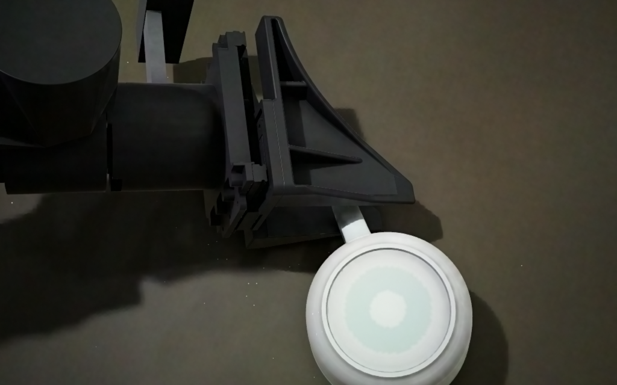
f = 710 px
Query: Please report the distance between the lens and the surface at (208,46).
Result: 485 millimeters
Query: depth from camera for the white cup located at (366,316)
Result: 332 millimeters
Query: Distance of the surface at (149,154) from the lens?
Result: 348 millimeters
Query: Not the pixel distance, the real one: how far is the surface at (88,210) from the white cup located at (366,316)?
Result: 214 millimeters
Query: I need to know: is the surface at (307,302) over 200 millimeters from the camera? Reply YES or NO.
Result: YES
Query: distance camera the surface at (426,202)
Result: 425 millimeters
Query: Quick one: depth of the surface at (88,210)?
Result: 455 millimeters
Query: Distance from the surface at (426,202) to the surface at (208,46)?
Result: 185 millimeters
